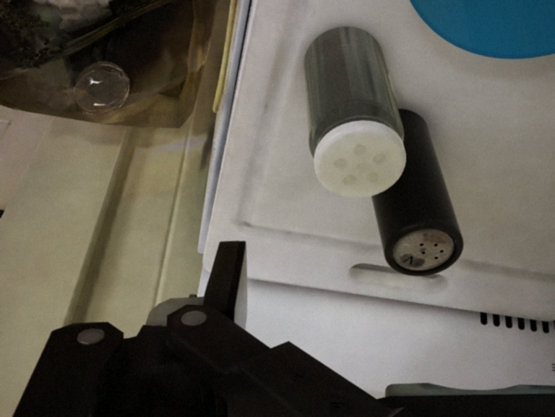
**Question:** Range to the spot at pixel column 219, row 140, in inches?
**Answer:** 17.4 inches

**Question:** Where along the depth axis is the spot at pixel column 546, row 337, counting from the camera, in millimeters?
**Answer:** 475 millimeters

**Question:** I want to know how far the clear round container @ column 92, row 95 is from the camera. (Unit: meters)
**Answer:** 0.481 meters

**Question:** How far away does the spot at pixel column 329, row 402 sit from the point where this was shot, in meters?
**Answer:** 0.085 meters

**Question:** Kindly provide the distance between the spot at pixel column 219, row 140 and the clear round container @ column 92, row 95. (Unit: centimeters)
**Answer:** 12.2 centimeters

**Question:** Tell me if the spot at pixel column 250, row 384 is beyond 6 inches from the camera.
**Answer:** no

